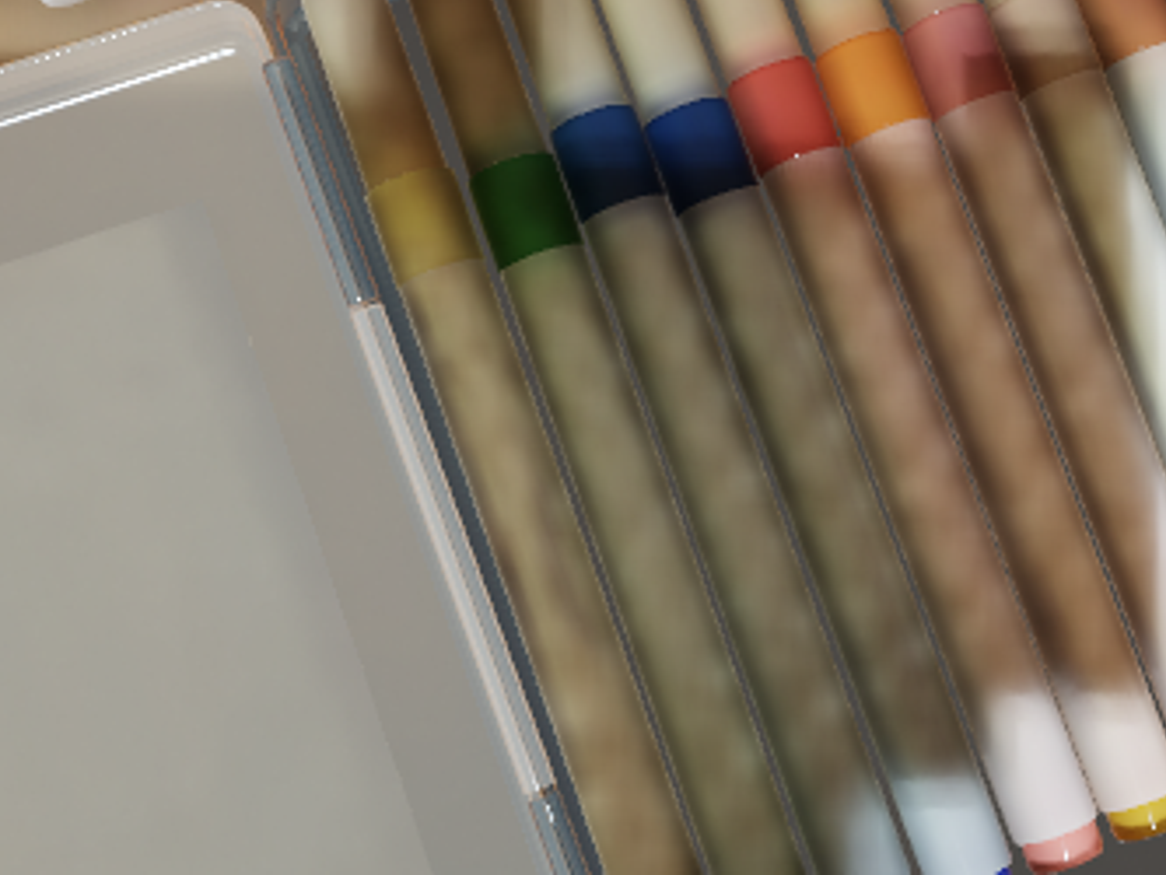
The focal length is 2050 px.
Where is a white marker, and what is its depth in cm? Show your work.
Location: (943, 582)
Edges: (837, 384), (920, 352)
Size in pixels = sqrt((920 - 837)^2 + (384 - 352)^2) = 89 px
Actual size: about 1.1 cm
Distance from the camera = focal length * actual size / size in pixels = 2050 * 1.1 / 89 = 25.3 cm
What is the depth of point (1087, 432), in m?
0.243
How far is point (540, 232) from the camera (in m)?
0.239
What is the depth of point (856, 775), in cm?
23.5
